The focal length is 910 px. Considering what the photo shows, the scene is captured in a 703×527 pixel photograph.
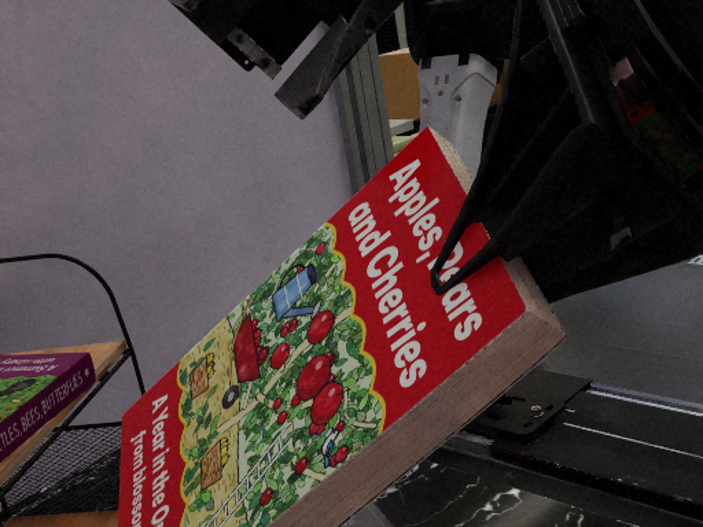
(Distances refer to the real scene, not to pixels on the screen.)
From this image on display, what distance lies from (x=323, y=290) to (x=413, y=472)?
0.466 meters

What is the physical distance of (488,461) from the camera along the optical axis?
2.637ft

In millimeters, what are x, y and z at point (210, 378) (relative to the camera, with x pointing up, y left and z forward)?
(-49, 60, 386)

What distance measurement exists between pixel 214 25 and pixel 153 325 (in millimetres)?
574

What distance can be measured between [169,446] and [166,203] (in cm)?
67.3

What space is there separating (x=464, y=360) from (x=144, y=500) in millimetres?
168

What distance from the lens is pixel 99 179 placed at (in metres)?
0.961

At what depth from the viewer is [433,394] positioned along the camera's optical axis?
0.906ft

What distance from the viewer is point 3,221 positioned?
0.891 meters

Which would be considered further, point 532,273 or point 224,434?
point 224,434

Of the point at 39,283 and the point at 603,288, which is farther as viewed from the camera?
the point at 603,288

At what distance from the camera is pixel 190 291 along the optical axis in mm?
1057

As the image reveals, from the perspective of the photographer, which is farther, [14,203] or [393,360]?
[14,203]

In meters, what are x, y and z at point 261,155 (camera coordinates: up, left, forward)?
(0.132, 0.110, 1.115)

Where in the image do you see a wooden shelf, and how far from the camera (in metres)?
(99, 352), 0.714 metres

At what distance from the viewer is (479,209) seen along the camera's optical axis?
0.310 meters

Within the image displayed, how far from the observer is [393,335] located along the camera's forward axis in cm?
30.8

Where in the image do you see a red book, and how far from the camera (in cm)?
[242, 427], 34.7 cm

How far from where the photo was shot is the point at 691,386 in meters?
0.844
